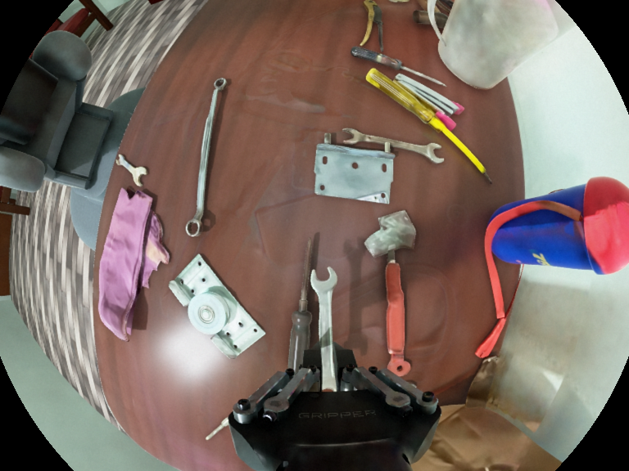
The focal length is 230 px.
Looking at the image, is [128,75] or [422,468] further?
[128,75]

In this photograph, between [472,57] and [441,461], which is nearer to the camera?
[441,461]

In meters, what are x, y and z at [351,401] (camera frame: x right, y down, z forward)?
(0.017, 0.077, 0.088)

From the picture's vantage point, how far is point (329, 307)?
18.7 centimetres

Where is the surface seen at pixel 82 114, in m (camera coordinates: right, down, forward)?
(-0.573, -0.300, 0.306)

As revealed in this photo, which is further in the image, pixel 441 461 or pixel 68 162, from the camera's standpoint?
pixel 68 162

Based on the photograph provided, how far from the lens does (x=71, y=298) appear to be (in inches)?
27.99

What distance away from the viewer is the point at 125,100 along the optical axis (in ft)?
1.546

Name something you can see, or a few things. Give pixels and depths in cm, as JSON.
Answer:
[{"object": "purple cloth", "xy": [133, 249], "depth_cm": 22.9}, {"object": "blue bottle", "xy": [540, 235], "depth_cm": 13.9}, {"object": "dark handled screwdriver", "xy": [370, 57], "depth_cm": 23.9}, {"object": "silver plate", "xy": [205, 303], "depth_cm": 21.7}]

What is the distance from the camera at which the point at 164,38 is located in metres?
0.789

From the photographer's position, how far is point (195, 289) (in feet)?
0.761

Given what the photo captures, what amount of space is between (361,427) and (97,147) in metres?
0.683

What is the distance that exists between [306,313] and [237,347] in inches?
3.62

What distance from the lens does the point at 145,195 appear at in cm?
23.6

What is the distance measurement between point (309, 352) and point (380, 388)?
71 mm

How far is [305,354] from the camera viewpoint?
146 mm

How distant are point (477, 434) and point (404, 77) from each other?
0.432 metres

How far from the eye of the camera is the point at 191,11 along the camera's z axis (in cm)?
80.1
